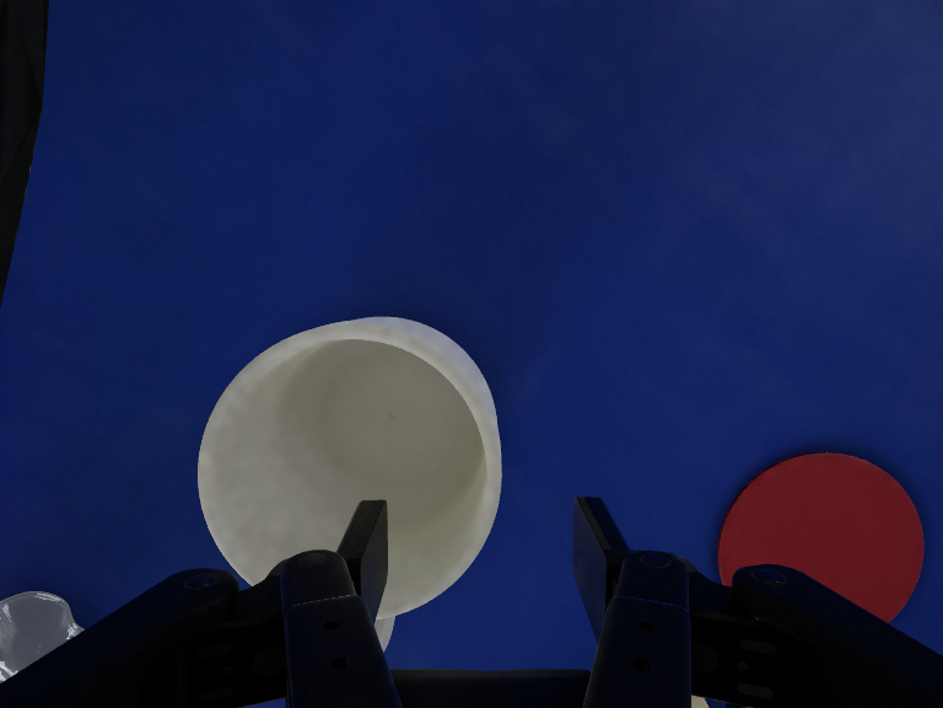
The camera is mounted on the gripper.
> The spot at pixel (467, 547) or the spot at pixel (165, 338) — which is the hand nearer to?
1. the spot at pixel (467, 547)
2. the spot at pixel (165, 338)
1
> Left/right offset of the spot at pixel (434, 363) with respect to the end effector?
13 millimetres to the left
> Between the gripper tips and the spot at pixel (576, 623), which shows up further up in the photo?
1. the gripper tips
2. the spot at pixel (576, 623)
1
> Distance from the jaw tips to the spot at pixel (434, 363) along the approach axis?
15 millimetres
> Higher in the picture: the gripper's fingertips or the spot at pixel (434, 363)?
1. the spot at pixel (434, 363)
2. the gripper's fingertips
1
